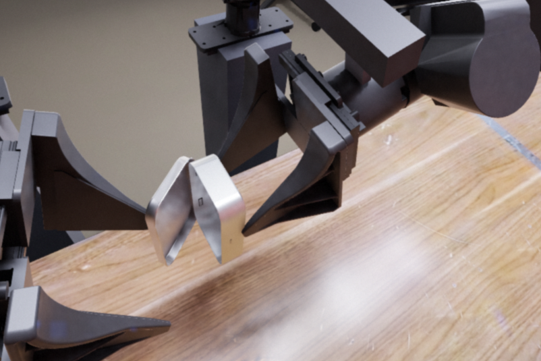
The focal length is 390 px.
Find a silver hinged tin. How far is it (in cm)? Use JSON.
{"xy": [185, 186], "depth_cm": 32.9}
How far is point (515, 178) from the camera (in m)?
0.601
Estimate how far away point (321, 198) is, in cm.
29.5
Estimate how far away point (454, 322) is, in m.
0.451
